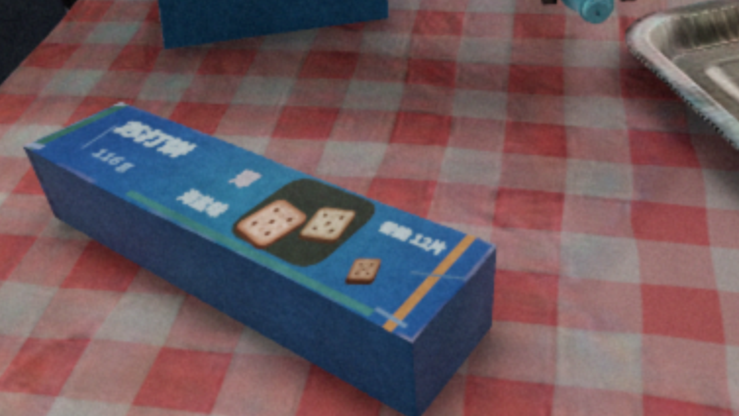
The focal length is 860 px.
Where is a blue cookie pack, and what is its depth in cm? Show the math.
Location: (185, 214)
Opposite edges: (216, 309), (295, 169)
Apparent size = √((295 - 216)² + (309 - 169)²) = 161 px
Real size ≈ 6.6 cm
Distance from the camera = focal length × real size / apparent size = 860 × 6.6 / 161 = 35.3 cm
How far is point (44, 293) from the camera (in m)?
0.376
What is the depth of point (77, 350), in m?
0.349
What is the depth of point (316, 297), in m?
0.298
